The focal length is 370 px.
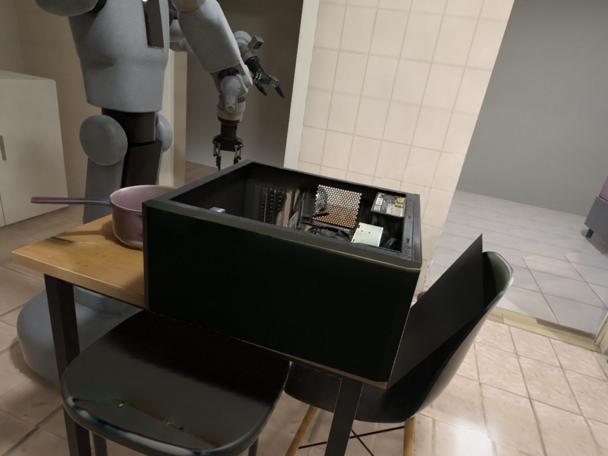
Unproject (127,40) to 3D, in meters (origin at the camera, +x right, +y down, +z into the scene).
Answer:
(-0.470, -0.498, 0.994)

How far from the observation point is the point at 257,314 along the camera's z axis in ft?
1.838

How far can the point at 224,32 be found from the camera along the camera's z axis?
0.850 m

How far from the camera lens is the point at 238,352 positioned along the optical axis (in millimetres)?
731

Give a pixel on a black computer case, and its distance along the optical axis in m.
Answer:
(232,278), 0.551 m

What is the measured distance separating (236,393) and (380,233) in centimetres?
36.7

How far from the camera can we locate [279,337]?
56.4cm

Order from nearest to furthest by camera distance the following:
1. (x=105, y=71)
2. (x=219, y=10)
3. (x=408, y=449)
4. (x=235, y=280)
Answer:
(x=235, y=280) → (x=219, y=10) → (x=408, y=449) → (x=105, y=71)

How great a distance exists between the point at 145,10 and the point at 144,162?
0.435m

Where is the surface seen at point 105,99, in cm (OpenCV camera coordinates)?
(-56.9, -36.9, 107.4)

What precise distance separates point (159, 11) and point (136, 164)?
17.51 inches

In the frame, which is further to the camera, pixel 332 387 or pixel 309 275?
pixel 332 387

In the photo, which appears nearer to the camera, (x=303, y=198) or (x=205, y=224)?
(x=205, y=224)

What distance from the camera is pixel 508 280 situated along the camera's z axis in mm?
800

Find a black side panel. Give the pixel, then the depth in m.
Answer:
(423, 331), 0.943 m

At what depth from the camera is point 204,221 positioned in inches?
20.87

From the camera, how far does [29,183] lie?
2.384 m

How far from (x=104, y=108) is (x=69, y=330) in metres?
0.658

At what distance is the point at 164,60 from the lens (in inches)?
44.29
